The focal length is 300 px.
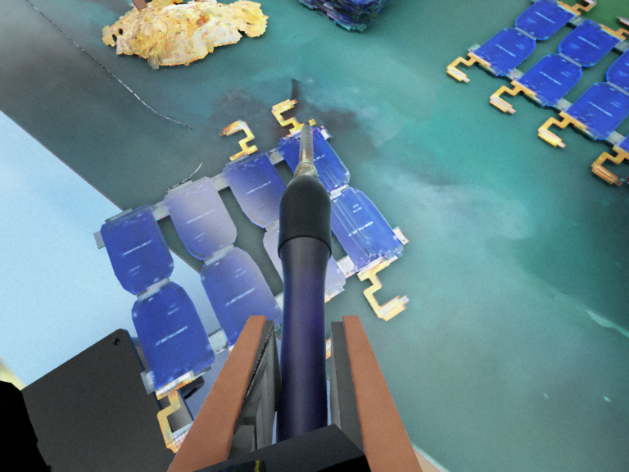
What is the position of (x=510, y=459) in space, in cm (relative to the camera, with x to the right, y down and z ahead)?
(9.8, 11.1, 14.9)

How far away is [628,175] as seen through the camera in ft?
0.660

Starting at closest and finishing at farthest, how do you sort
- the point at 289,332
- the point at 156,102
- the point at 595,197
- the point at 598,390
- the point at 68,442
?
the point at 289,332
the point at 598,390
the point at 595,197
the point at 156,102
the point at 68,442

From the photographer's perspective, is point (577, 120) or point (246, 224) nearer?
point (246, 224)

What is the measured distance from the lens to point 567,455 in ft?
0.491

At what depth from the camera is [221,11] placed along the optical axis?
0.835 feet

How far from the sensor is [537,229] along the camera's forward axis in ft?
0.635

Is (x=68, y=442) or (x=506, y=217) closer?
(x=506, y=217)

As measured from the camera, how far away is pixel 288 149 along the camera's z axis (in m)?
0.212

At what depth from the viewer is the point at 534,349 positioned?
167 millimetres

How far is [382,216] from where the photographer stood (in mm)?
193

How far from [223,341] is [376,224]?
115 mm

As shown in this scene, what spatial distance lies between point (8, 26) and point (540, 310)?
0.472 m

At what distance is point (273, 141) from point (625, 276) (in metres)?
0.242

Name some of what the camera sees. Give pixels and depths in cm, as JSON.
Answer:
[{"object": "black soldering iron", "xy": [300, 298], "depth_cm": 9.7}, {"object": "blue board panel", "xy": [565, 65], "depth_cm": 24.1}, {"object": "yellow connector", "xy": [238, 126], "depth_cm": 22.2}]

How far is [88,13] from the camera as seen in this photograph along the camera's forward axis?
0.889 feet

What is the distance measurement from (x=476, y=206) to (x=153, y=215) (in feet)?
0.697

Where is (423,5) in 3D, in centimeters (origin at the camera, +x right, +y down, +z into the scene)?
(9.9, -21.1, 27.4)
